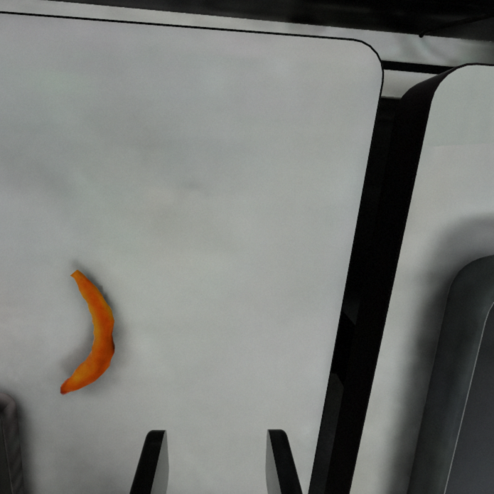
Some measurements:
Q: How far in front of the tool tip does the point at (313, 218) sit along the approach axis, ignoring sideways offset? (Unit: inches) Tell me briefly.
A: The point at (313, 218): 2.8 inches.
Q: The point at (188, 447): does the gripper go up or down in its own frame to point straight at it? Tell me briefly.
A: Move the gripper down.
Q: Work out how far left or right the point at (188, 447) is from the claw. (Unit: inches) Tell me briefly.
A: For the point at (188, 447): 0.8 inches to the left.
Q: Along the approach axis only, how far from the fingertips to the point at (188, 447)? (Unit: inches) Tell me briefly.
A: 2.9 inches or so.
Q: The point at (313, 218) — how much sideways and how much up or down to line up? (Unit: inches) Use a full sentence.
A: Move the gripper 2.1 inches to the right and 2.8 inches up.
